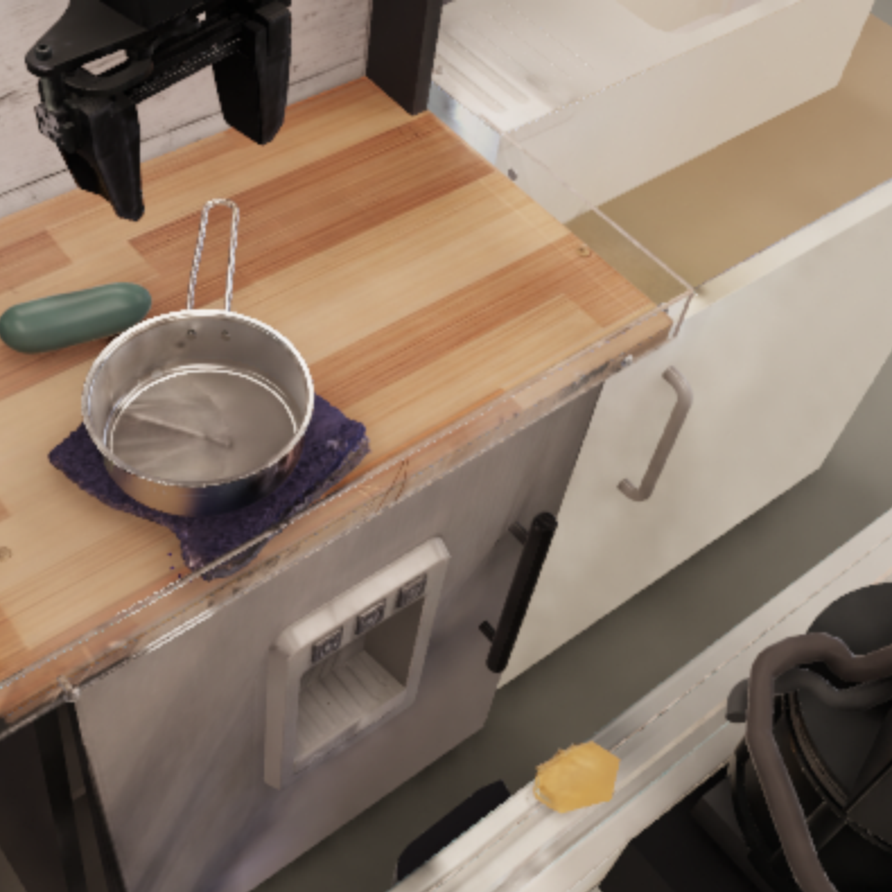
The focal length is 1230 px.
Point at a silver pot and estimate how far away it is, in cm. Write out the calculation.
Position in the image: (245, 394)
Edges: (83, 416), (278, 332)
Apparent size = √((278 − 83)² + (416 − 332)²) = 212 px
Actual size ≈ 9.2 cm
Distance from the camera = focal length × actual size ÷ apparent size = 1230 × 9.2 ÷ 212 = 53.4 cm
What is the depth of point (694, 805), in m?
0.464
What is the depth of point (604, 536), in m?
0.933
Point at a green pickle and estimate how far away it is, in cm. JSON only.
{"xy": [93, 303], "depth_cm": 56.9}
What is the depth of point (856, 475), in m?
1.255
